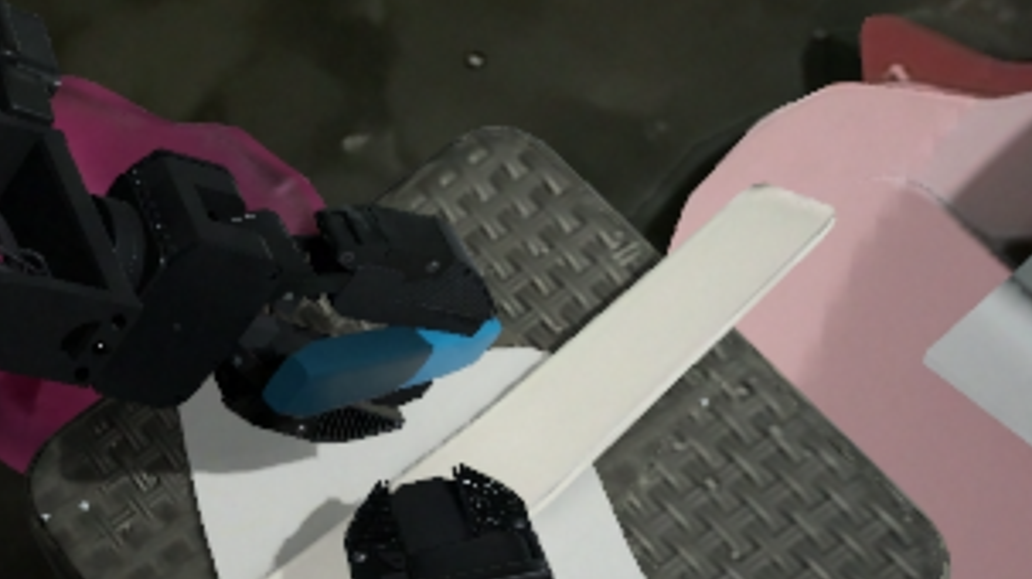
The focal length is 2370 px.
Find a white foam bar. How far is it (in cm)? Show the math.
Position in the image: (635, 359)
Endpoints: (591, 323), (657, 401)
Span in pixels = sqrt((657 - 591)^2 + (401 - 323)^2) = 102 px
Actual span ≈ 4.6 cm
Depth = focal length * actual span / span in pixels = 2370 * 4.6 / 102 = 106.9 cm
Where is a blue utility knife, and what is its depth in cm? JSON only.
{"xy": [427, 355], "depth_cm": 94.1}
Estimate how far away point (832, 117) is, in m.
1.51
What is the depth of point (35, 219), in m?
0.87
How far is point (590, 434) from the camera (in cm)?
103.1
